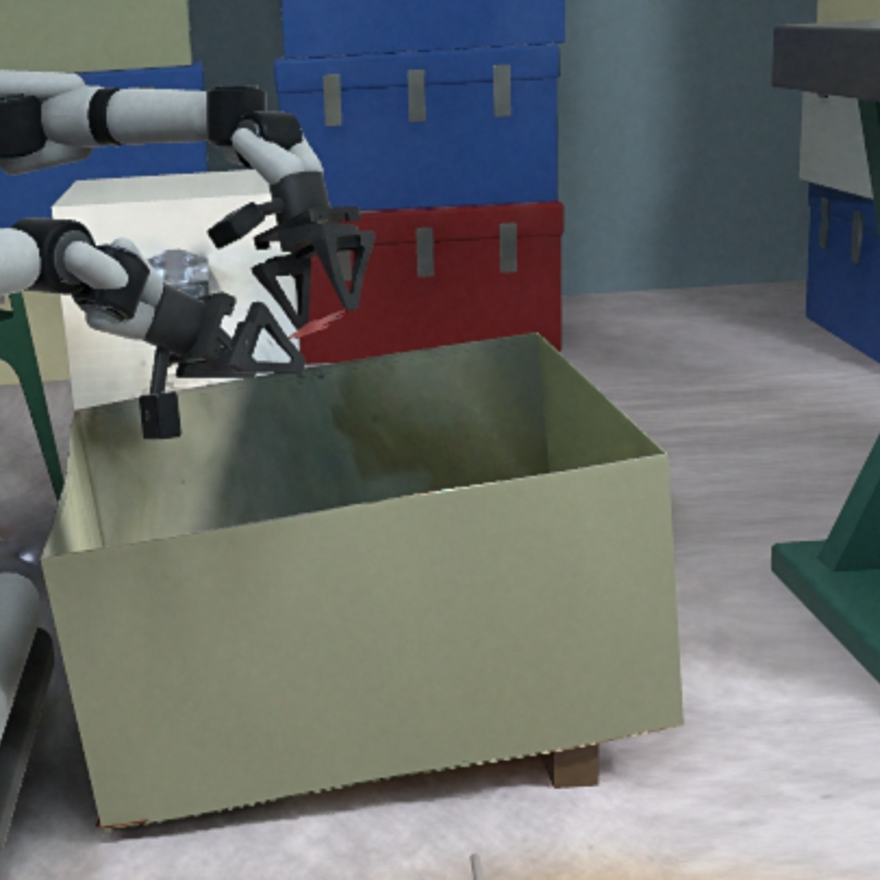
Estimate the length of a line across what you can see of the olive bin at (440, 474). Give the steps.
Physical size ≈ 64.4 cm
Opposite edges: (56, 626), (670, 516)
Size in the image = √((670 − 56)² + (626 − 516)²) = 624 px
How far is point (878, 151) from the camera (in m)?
1.71
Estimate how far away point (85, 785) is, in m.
1.54
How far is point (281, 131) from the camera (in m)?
1.34
